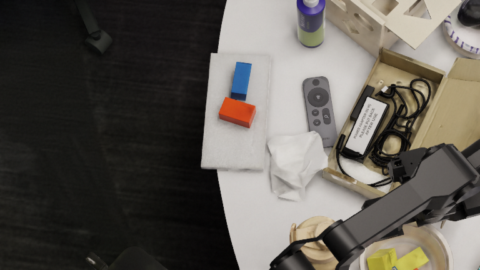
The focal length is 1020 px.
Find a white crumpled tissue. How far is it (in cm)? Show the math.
Pixel: (297, 166)
Opposite edges: (295, 135), (302, 201)
Span in pixels = sqrt((302 - 295)^2 + (201 - 135)^2) = 66 px
Physical span: about 12.2 cm
Distance from the camera = focal length * physical span / span in pixels = 1020 * 12.2 / 66 = 188.5 cm
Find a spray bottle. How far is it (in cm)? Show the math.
Pixel: (309, 36)
Opposite edges: (297, 24), (324, 24)
Span in pixels = 324 - 297 = 27 px
Physical span: about 5.0 cm
Distance from the camera = focal length * physical span / span in pixels = 1020 * 5.0 / 27 = 188.9 cm
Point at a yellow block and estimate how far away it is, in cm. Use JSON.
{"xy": [380, 259], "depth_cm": 169.1}
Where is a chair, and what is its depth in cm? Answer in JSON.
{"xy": [86, 13], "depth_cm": 274.2}
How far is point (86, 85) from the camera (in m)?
2.776
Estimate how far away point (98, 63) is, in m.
2.798
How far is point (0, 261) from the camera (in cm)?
261.4
